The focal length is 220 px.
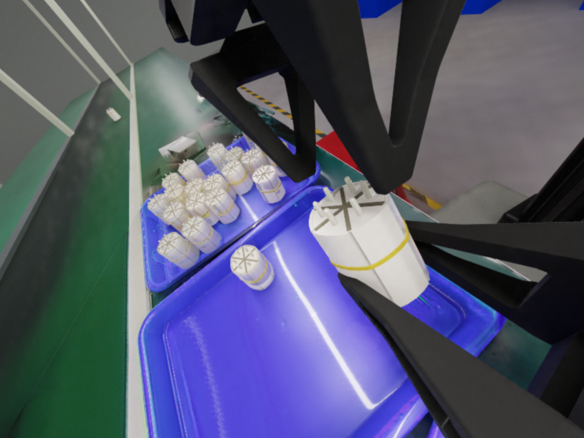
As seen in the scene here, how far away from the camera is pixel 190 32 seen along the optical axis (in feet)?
0.232

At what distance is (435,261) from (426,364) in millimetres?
64

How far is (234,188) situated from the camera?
1.304ft

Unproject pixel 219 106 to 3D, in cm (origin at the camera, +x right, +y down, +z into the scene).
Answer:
(-3.9, -5.8, 10.4)

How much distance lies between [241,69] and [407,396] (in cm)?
26.5

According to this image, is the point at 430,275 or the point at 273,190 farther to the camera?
the point at 273,190

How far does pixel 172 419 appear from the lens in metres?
0.233

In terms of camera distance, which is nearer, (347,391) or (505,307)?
(505,307)

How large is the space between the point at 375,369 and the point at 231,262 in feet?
0.595

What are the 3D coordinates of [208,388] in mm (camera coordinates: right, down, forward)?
(-100, 188, 248)

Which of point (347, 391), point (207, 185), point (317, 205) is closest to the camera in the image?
point (317, 205)

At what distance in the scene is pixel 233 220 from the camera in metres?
0.374

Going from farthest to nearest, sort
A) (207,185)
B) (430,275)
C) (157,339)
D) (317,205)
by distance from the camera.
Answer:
(207,185), (157,339), (430,275), (317,205)

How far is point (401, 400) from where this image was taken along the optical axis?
0.202 m

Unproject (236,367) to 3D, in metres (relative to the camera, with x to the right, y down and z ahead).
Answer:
(-0.069, 0.166, 0.252)

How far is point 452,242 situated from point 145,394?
32.2cm

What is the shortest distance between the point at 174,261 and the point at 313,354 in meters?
0.231

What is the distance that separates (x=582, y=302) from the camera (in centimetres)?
8.8

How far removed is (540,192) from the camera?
63.3 centimetres

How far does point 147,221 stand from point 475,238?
1.640 feet

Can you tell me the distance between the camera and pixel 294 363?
24.1cm

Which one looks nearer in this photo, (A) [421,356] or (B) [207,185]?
(A) [421,356]

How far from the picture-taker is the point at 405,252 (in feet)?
0.341
